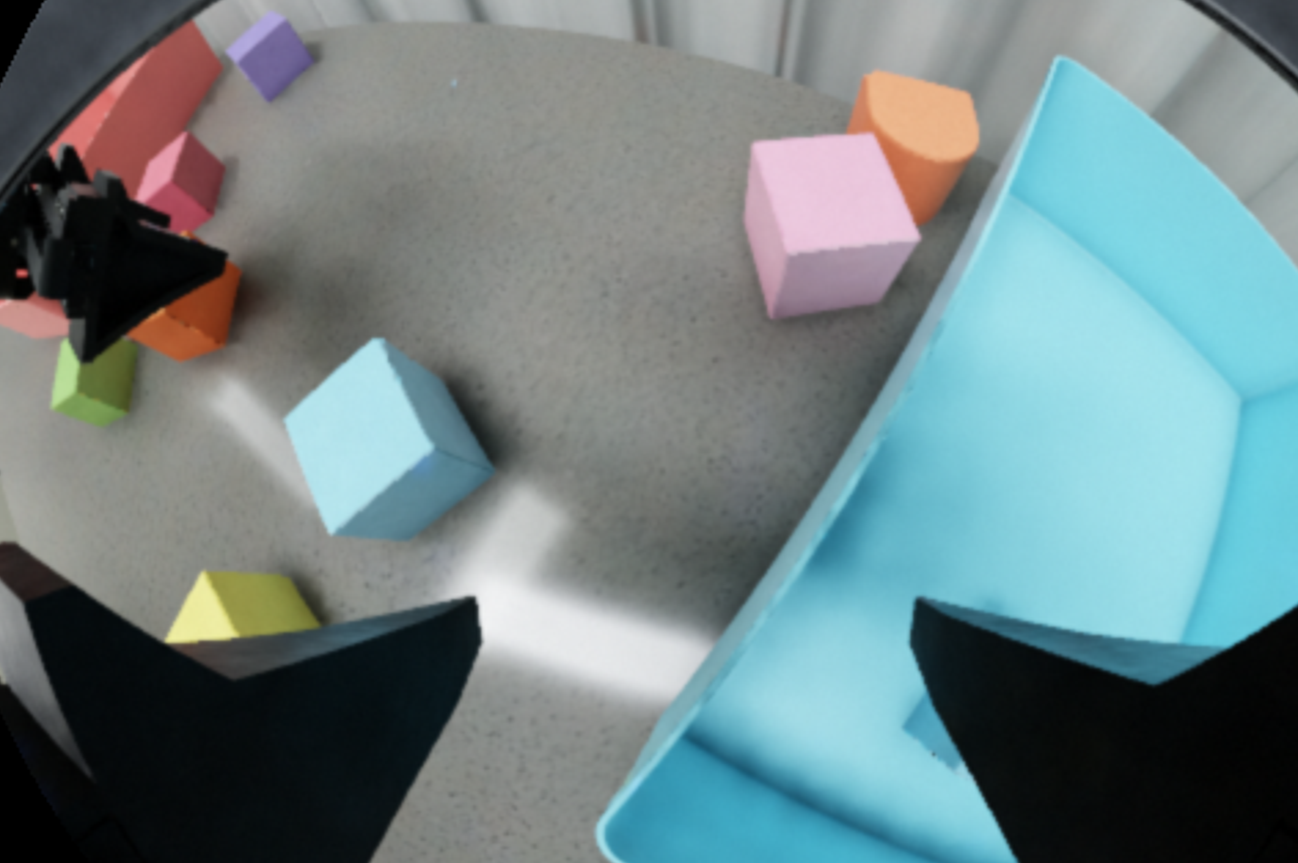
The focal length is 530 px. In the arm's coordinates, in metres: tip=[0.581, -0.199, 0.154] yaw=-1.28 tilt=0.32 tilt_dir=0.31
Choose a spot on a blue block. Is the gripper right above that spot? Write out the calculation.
Blue block: pixel (408, 465)
Spot straight below the gripper: (701, 588)
Offset right in the image: about -0.099 m
Offset up in the image: about 0.040 m
Image right, in the arm's axes = (cos(yaw), sin(yaw)) = (cos(-1.28), sin(-1.28)) = (0.287, -0.958)
Image up, in the arm's axes = (-sin(yaw), cos(yaw)) = (0.958, 0.287)
Move = offset right * image right + offset up * image up = -0.099 * (0.287, -0.958) + 0.040 * (0.958, 0.287) = (0.010, 0.106) m
New position = tip + move = (0.581, -0.199) + (0.010, 0.106) = (0.591, -0.093) m
Length of the move = sqrt(0.010^2 + 0.106^2) = 0.106 m
Lined up (within 0.02 m)? 0.106 >= 0.02, so no
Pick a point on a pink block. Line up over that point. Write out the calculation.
Pink block: pixel (815, 259)
Spot straight below the gripper: (701, 588)
Offset right in the image: about 0.043 m
Offset up in the image: about 0.119 m
Image right, in the arm's axes = (cos(yaw), sin(yaw)) = (cos(-1.28), sin(-1.28)) = (0.287, -0.958)
Image up, in the arm's axes = (-sin(yaw), cos(yaw)) = (0.958, 0.287)
Move = offset right * image right + offset up * image up = 0.043 * (0.287, -0.958) + 0.119 * (0.958, 0.287) = (0.126, -0.007) m
New position = tip + move = (0.581, -0.199) + (0.126, -0.007) = (0.707, -0.206) m
Length of the move = sqrt(0.126^2 + (-0.007)^2) = 0.126 m
Lined up already (within 0.02 m)? 0.126 >= 0.02, so no
